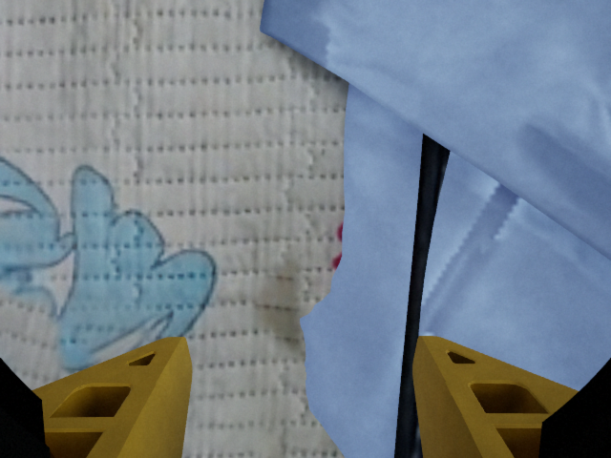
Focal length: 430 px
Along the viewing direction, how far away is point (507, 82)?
0.149 m
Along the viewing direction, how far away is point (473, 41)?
0.150 m
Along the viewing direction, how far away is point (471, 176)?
0.157 m
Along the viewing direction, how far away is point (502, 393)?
0.085 m
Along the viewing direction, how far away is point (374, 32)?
0.151 m
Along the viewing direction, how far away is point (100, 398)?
0.084 m
